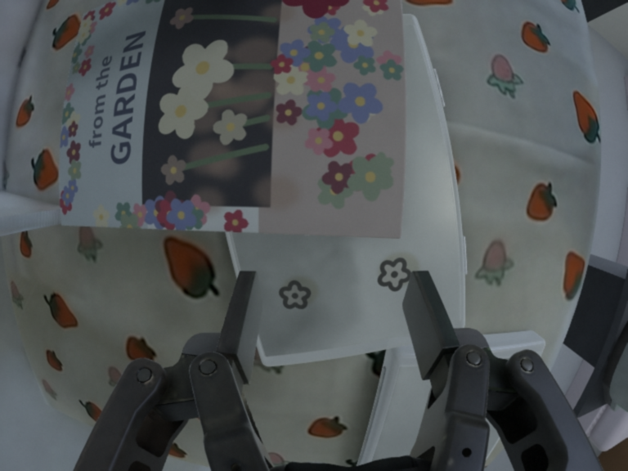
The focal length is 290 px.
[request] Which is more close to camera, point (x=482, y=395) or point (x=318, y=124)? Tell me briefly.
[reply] That's point (x=482, y=395).
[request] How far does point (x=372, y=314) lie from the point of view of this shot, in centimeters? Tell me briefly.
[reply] I'd say 15.8cm.
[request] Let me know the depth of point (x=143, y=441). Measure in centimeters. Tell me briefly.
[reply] I'd say 6.2cm.
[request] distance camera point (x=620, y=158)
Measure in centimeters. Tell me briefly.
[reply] 78.4cm from the camera.
